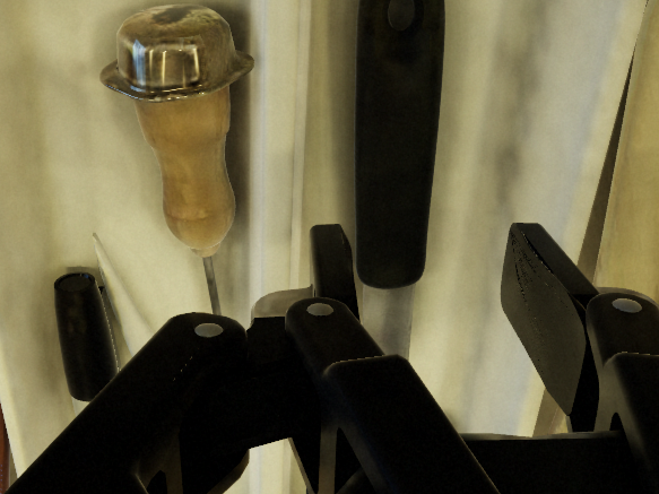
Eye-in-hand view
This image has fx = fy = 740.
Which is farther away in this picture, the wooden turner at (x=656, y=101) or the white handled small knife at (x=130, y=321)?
the white handled small knife
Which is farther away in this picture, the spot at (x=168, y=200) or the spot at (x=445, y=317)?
the spot at (x=445, y=317)
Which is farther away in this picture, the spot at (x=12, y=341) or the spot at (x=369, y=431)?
the spot at (x=12, y=341)
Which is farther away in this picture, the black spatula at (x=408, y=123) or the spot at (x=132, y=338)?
the spot at (x=132, y=338)
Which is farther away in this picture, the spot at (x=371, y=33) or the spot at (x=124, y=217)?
the spot at (x=124, y=217)
